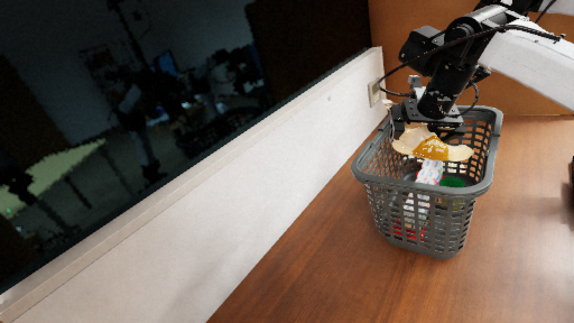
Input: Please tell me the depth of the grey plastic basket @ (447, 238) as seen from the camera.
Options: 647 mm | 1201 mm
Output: 647 mm
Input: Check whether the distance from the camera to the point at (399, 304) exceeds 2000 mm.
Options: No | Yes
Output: No
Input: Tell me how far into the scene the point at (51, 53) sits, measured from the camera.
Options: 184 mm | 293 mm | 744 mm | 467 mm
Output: 467 mm
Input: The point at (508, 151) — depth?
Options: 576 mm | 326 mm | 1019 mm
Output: 1019 mm
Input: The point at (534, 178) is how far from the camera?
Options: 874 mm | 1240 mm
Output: 874 mm
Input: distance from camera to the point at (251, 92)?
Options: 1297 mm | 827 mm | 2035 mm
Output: 827 mm
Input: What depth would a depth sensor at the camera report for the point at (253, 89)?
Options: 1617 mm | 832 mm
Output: 832 mm
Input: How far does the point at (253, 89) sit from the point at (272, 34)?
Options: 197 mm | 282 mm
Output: 197 mm
